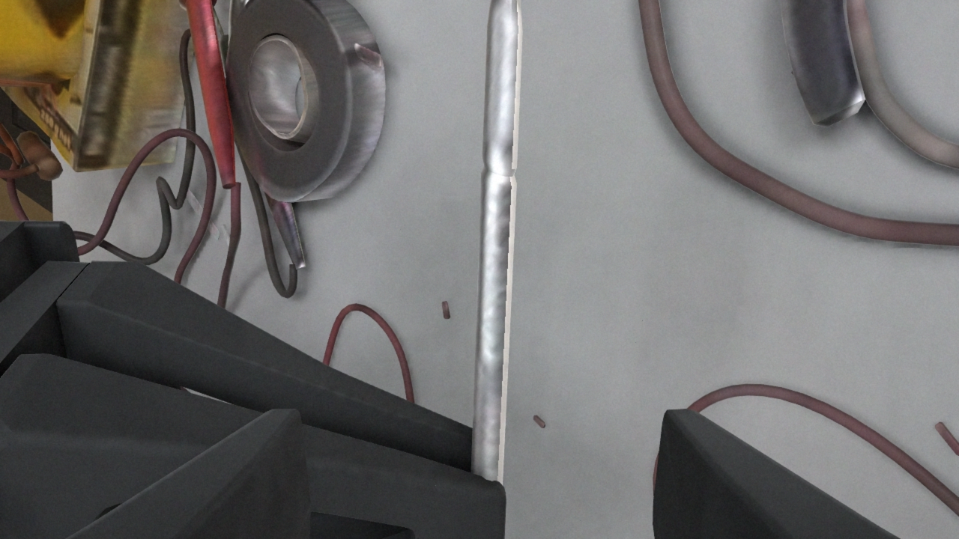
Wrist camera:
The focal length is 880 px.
gripper tip distance to the slender silver rod at pixel (500, 32) - 2.3 inches.
fingertips to the dark grey pliers at pixel (832, 87) - 5.4 inches.
forward TCP travel left to the dark grey tape roll at pixel (276, 155) - 9.8 inches.
forward reach from the gripper tips to the red wire at pixel (877, 439) - 3.9 inches.
forward distance from the gripper tips along the approach axis to the red probe at pixel (221, 127) - 9.9 inches.
